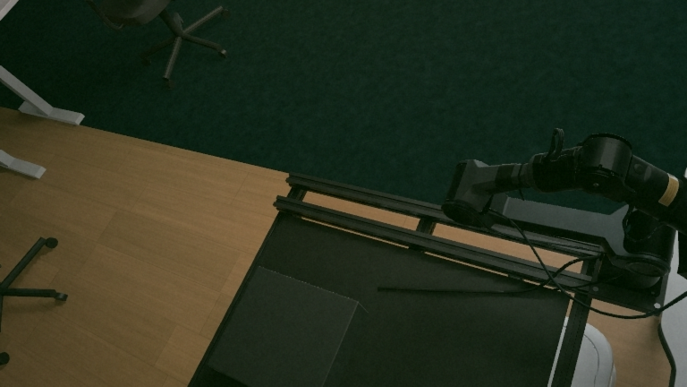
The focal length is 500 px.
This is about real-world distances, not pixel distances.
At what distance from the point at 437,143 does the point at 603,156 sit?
153.2 cm

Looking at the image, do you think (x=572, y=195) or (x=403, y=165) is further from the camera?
(x=403, y=165)

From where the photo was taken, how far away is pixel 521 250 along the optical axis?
70.66 inches

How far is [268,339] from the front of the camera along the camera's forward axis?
1018mm

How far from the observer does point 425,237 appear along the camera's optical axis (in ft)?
3.501

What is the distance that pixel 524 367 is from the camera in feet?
2.950

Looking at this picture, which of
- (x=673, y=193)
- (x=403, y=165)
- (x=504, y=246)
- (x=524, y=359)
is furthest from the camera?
(x=403, y=165)

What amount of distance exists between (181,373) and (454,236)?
1.212 m

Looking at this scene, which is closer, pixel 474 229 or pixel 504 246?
pixel 474 229

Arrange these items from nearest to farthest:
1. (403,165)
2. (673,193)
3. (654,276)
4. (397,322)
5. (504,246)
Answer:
(673,193) < (654,276) < (397,322) < (504,246) < (403,165)

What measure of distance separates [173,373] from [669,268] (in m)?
1.841

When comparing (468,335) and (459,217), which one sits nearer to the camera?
(459,217)

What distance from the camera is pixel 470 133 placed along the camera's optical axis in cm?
211.1

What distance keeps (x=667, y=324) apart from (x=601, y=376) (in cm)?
40.7

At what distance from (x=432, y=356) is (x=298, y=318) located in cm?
27.5

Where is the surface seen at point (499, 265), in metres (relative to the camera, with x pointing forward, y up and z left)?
(0.983, -0.141, -0.306)

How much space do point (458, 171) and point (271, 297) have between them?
48.2 cm

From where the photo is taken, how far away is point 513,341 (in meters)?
0.928

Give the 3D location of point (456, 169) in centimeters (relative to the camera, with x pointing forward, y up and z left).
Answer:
(86.9, 4.1, -19.6)

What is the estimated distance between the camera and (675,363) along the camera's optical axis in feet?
2.762

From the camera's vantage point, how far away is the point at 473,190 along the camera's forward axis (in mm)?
798

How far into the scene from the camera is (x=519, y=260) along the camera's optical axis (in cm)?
97.6

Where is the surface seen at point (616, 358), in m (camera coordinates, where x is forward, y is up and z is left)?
(1.528, -0.503, -0.833)
